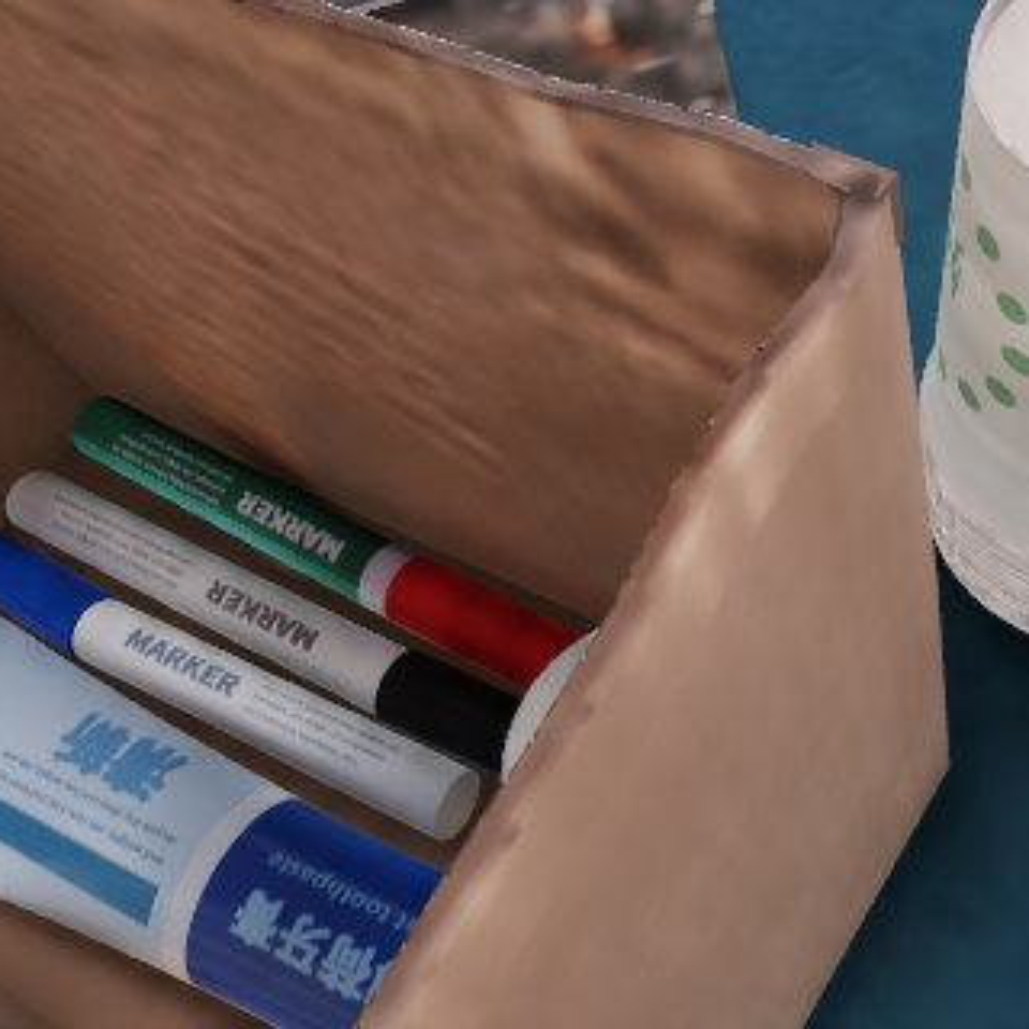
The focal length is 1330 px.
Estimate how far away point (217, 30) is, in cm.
15.1
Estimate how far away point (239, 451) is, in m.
0.308
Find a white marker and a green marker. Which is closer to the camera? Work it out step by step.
White marker: at (239, 705), depth ~ 26.7 cm
Green marker: at (127, 448), depth ~ 30.5 cm
Compare the depths: 26.7 < 30.5
Answer: white marker
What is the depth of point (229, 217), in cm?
19.4
